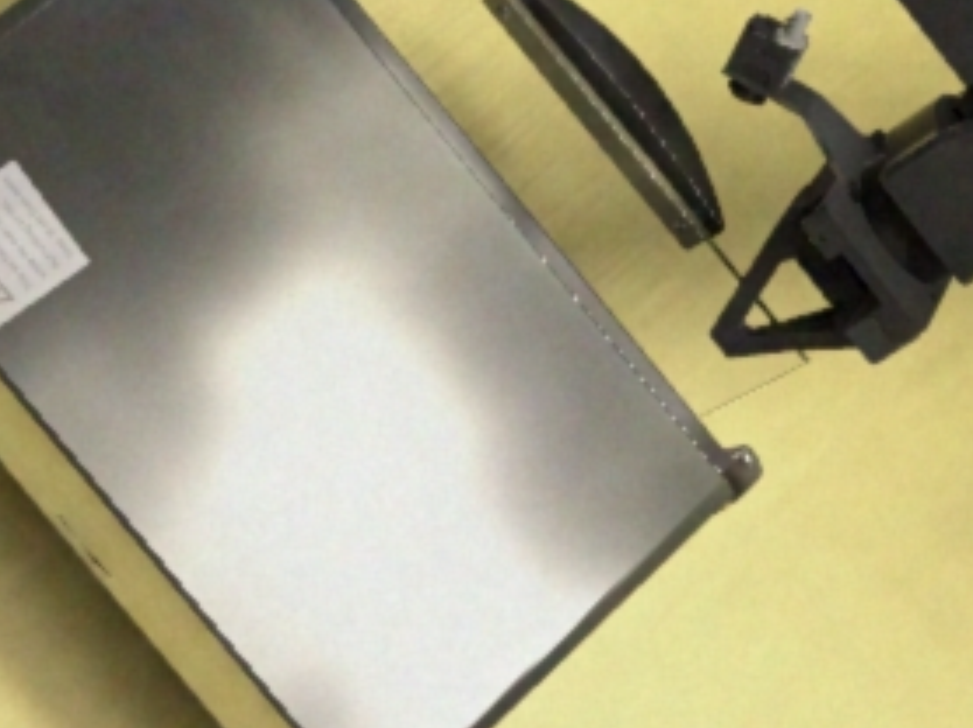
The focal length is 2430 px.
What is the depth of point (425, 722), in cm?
97.8
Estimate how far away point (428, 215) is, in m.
1.021
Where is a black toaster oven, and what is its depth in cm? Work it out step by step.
Pixel: (162, 218)
Endpoints: (54, 528), (628, 49)
Span in the image = √((628 − 54)² + (528 − 49)²) = 748 px
Physical span ≈ 32.5 cm
Distance from the camera = focal length × physical span ÷ span in the image = 2430 × 32.5 ÷ 748 = 105.6 cm
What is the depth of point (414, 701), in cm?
97.8
